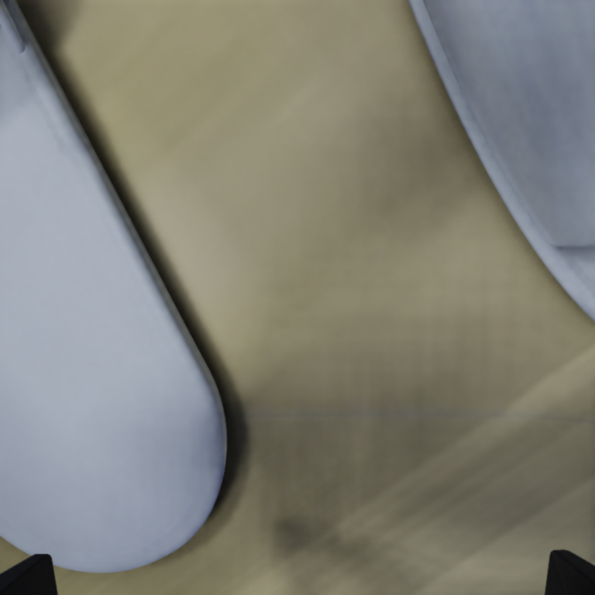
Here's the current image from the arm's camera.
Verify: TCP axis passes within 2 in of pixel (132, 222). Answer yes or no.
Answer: No
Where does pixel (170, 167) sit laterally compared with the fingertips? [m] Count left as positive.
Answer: 0.035
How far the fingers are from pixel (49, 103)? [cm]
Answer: 12.3
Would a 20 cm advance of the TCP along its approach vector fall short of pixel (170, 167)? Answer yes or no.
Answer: No
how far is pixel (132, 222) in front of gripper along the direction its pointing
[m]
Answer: 0.069
